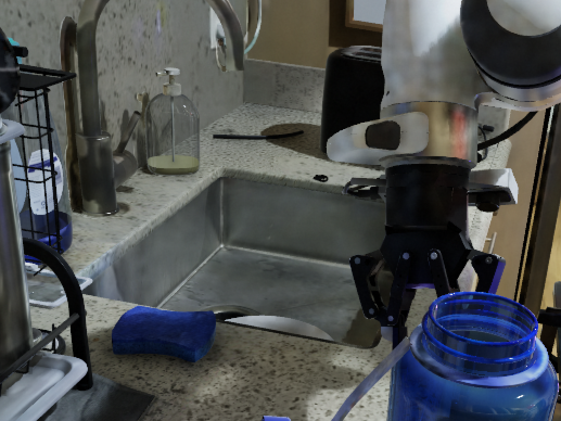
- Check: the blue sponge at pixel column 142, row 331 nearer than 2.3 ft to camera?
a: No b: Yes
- a
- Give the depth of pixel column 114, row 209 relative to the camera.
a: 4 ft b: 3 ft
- a
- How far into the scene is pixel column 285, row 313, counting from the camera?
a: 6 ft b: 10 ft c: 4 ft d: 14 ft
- c
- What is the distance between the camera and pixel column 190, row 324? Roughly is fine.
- 3 ft
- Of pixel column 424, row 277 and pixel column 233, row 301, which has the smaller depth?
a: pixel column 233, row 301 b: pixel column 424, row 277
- b
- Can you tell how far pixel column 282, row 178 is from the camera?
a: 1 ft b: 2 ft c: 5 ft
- c
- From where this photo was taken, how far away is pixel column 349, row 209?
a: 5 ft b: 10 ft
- a
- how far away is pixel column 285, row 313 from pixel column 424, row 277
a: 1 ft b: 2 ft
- b
